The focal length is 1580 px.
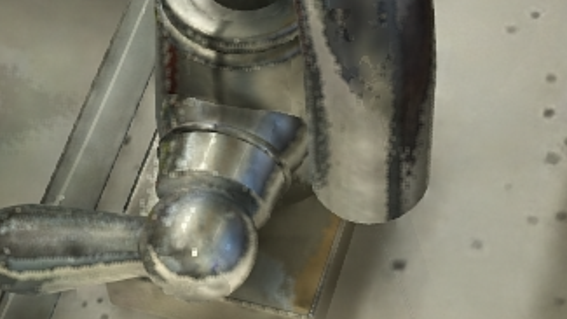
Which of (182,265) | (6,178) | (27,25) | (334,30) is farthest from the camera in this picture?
(27,25)

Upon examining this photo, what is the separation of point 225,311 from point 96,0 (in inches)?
7.04

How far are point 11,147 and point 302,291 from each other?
0.515ft

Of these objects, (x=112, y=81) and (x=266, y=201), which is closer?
(x=266, y=201)

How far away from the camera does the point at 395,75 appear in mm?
212

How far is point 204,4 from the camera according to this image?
32.2 centimetres

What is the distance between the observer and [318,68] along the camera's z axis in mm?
214

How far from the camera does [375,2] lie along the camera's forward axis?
0.669 ft

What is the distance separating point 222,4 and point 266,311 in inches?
2.84

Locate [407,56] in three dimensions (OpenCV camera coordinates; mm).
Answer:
(16, -14, 211)

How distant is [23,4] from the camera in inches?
19.96

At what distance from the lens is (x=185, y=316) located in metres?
0.365

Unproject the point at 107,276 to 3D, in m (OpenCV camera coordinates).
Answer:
(-0.038, 0.025, 0.336)

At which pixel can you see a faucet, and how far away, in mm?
[379,110], 216 mm

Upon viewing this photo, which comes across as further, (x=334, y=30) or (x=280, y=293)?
(x=280, y=293)

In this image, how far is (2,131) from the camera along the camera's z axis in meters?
0.480

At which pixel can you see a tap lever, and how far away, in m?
(40,250), 0.338 m

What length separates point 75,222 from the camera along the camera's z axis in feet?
1.109
